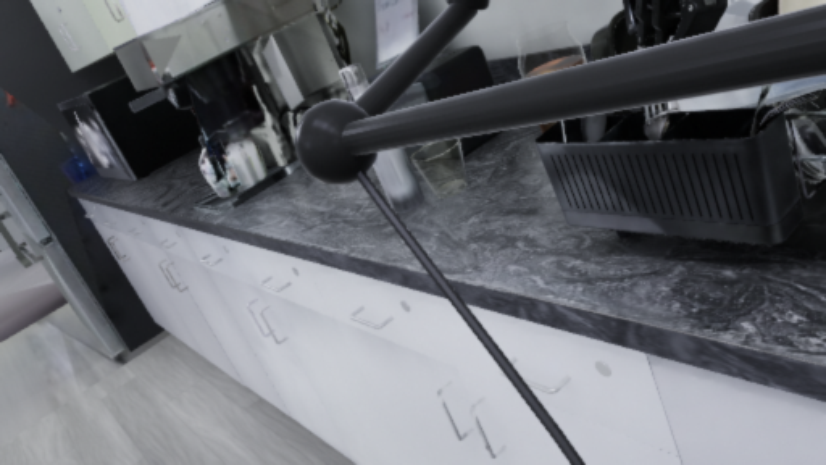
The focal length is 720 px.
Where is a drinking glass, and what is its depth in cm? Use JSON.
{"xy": [439, 175], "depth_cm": 119.6}
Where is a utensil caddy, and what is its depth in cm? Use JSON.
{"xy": [697, 178], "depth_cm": 65.9}
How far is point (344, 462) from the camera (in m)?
2.133
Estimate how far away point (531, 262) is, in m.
0.898
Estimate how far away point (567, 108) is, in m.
0.208
